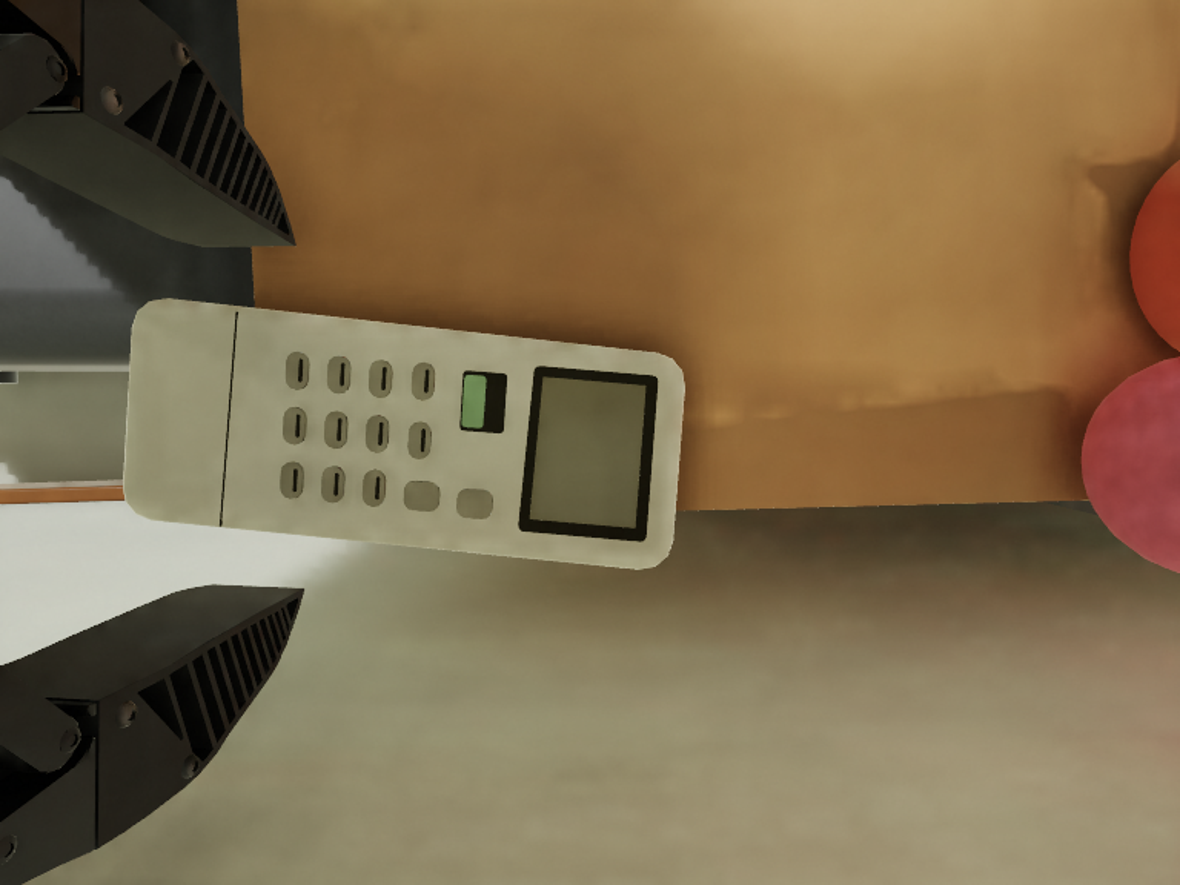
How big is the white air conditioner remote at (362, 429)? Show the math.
True size ≈ 13.8 cm
Opposite edges: (127, 406), (678, 462)
Apparent size = sqrt((678 - 127)^2 + (462 - 406)^2) = 554 px
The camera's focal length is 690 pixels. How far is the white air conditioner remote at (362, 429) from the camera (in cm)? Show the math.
Depth = focal length * true size / apparent size = 690 * 13.8 / 554 = 17.2 cm
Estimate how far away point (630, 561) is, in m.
0.17
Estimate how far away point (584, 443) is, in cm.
17.3
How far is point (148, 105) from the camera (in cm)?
11.7
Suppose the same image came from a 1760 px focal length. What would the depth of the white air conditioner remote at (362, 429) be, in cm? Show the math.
Depth = focal length * true size / apparent size = 1760 * 13.8 / 554 = 43.8 cm
